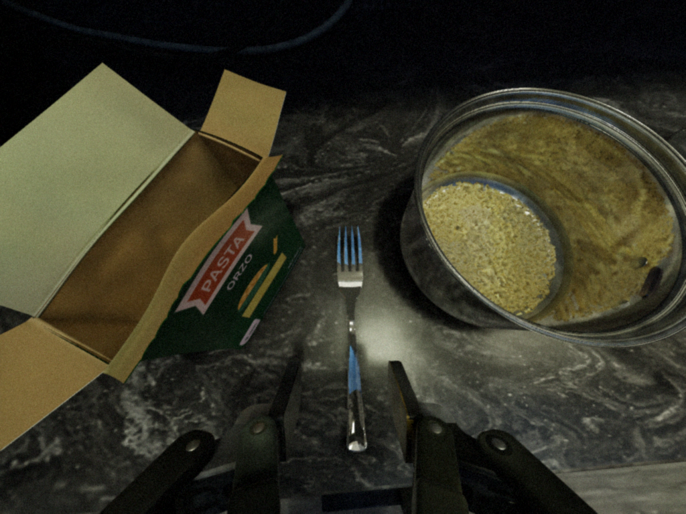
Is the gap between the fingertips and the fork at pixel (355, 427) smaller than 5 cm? no
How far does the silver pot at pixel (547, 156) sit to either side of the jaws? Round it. 18 cm right
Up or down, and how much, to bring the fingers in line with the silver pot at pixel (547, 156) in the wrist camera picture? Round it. 14 cm up
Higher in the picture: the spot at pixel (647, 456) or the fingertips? the fingertips
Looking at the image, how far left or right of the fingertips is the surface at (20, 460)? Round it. 26 cm left
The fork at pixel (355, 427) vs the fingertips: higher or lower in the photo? lower
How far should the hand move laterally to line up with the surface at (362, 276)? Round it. 2 cm right
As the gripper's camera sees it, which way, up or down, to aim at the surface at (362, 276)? up
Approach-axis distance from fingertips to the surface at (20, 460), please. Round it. 4 cm
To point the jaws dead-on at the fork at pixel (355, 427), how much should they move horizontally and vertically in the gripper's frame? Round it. 1 cm right, 8 cm down
